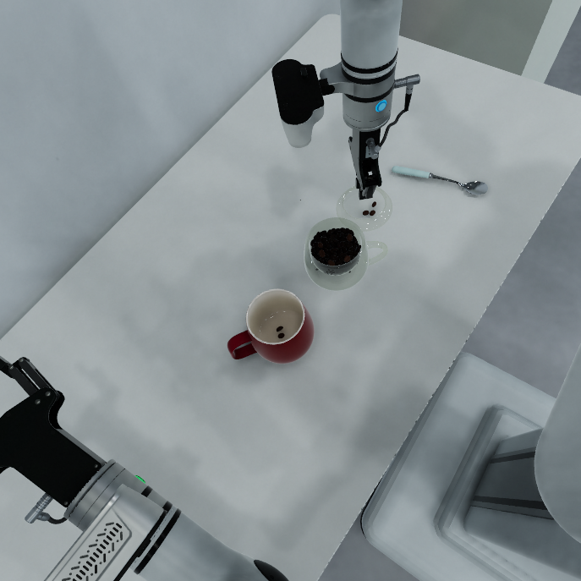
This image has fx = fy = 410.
**Question:** how far the red cup near (284,303) from point (478,306)
Answer in inches. A rough figure will do. Just the number.
**Answer:** 11

**Question:** 10 inches: is the glass near (315,272) farther than that from the camera? Return a boolean.
**Answer:** true

**Question:** how far away is the spoon near (473,188) from the camera in this shot
Answer in inches. A rough figure will do. Just the number.
**Answer:** 27

**Question:** From the camera, how far is the red cup near (284,303) (inches)? A rough figure will do. Just the number.
**Answer:** 24

**Question:** I'd like the distance from the camera to point (39,264). Answer in inches. A rough figure will do. Just the number.
**Answer:** 27

**Question:** How far is point (68,524) from me, looking through this camera (inches)? A rough figure will do. Just the number.
**Answer:** 21

**Question:** In this image, which is closer: point (312,452) or point (396,50)?
**Answer:** point (396,50)

